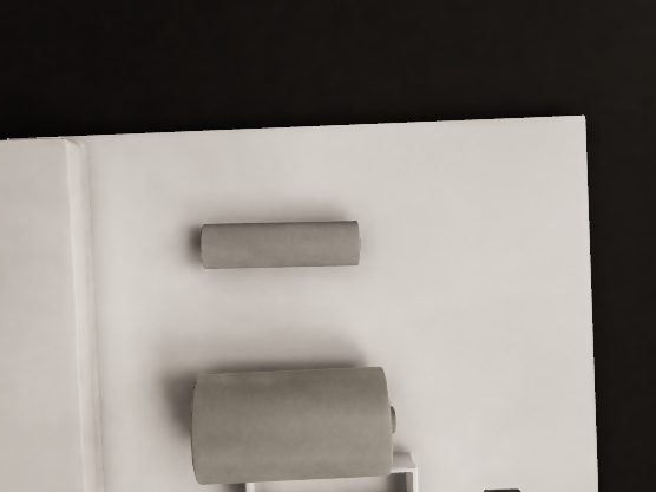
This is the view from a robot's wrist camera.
Which sits closer to the camera, pixel (438,13) or the thick gray cylinder at pixel (360,417), in this frame? Answer in a sentence.
Answer:
Depth-wise, of pixel (438,13) and the thick gray cylinder at pixel (360,417), the nearer is the thick gray cylinder at pixel (360,417).
Between the thick gray cylinder at pixel (360,417) and the thin gray cylinder at pixel (255,244), what's the distance? Answer in a sentence.
Answer:
A straight line from the thick gray cylinder at pixel (360,417) to the thin gray cylinder at pixel (255,244) would be 2.4 inches long.
Report the depth value at pixel (90,248). Answer in a sentence.
Answer:
From the viewpoint of this photo, pixel (90,248) is 8.6 inches away.
